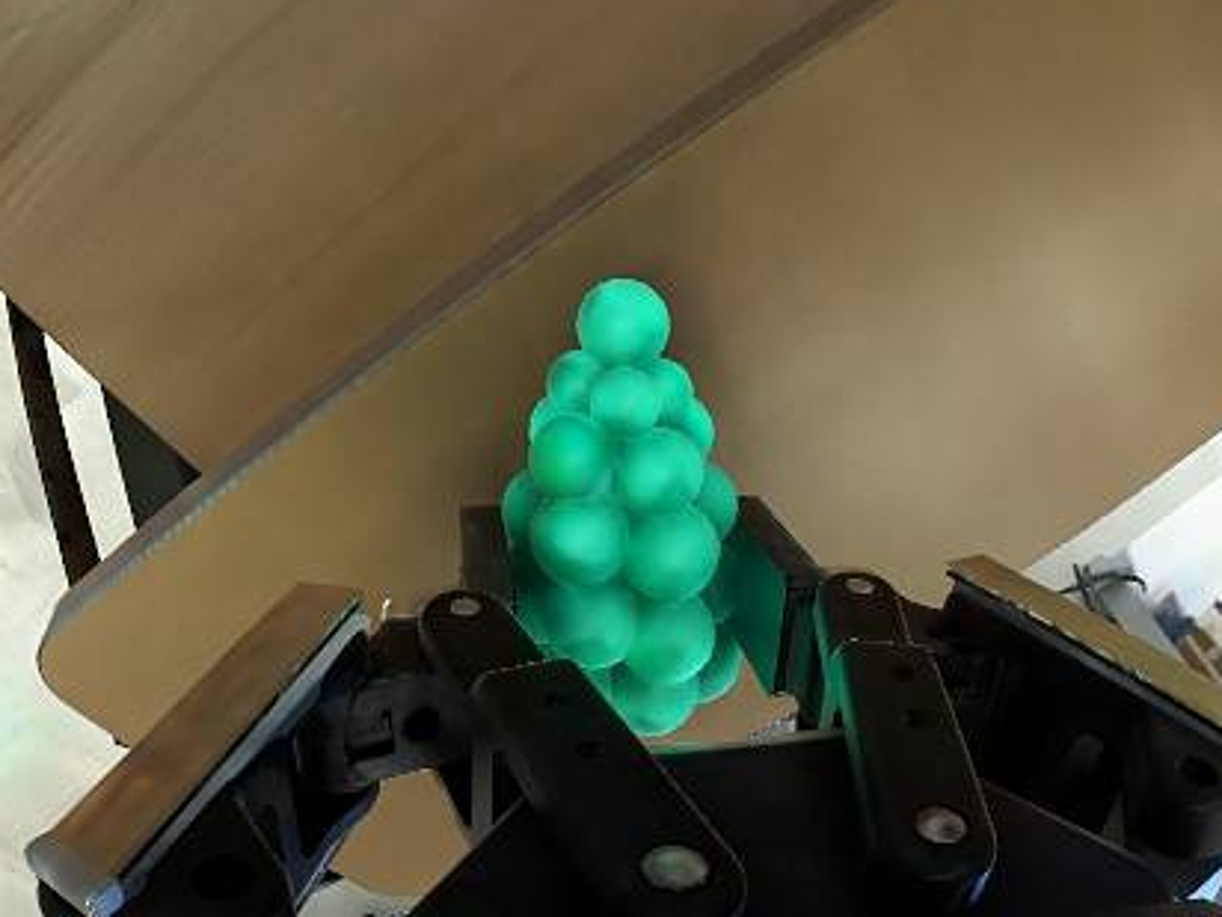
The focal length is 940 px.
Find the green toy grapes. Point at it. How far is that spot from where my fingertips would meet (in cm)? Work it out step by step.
Where the fingertips would meet: pixel (607, 544), depth: about 17.3 cm
Green toy grapes: pixel (600, 568), depth: about 14.1 cm
Forward = object depth - fingertip depth = 14.1 - 17.3 = -3.2 cm
Right of the fingertips: about -0.5 cm
Down from the fingertips: about 0.2 cm
Distance = sqrt(forward^2 + right^2 + down^2) = sqrt((-3.2)^2 + (-0.5)^2 + 0.2^2) = 3.2 cm
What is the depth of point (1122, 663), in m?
0.097
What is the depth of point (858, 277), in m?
0.167
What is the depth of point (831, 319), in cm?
17.2
